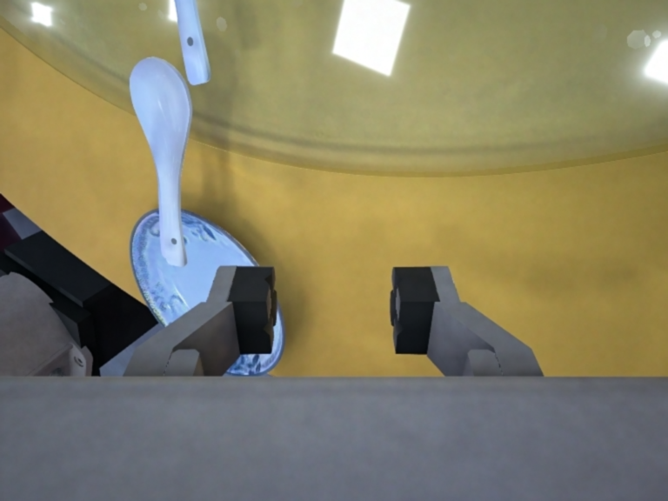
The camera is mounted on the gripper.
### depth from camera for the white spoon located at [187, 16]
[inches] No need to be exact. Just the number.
10

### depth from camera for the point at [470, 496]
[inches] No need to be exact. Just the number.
3

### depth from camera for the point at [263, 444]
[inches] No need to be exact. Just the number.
3

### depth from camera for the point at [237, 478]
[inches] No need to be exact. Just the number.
3

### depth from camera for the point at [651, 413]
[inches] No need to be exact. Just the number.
3

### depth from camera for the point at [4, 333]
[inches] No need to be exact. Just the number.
22

